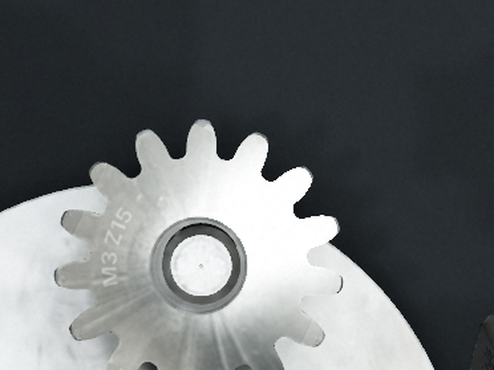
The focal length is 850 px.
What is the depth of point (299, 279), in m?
0.148
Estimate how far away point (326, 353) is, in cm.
17.8
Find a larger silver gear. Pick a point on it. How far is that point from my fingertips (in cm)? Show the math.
Where the fingertips would meet: pixel (220, 331), depth ≈ 12.2 cm
Larger silver gear: pixel (238, 330), depth ≈ 14.9 cm
Ahead = object depth − fingertip depth = 14.9 − 12.2 = 2.7 cm
Right of the fingertips ≈ 0.4 cm
Down from the fingertips ≈ 0.2 cm
Total distance = √(ahead² + right² + down²) = √(2.7² + 0.4² + 0.2²) = 2.7 cm
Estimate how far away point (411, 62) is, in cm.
18.5
